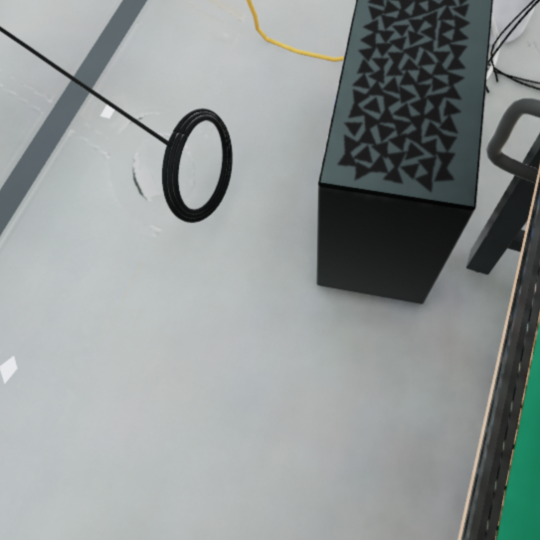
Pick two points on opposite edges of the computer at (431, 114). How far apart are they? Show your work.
True size: about 23.7 cm
Edges: (336, 97), (483, 124)
Size in the image = sqrt((483 - 336)^2 + (124 - 97)^2) = 149 px
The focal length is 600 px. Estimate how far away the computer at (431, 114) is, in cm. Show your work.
Distance from the camera = focal length * true size / size in the image = 600 * 23.7 / 149 = 95.4 cm
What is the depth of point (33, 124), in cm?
159.8
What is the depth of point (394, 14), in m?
1.057
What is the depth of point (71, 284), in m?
1.392
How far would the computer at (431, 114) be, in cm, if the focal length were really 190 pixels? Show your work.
Distance from the camera = focal length * true size / size in the image = 190 * 23.7 / 149 = 30.2 cm
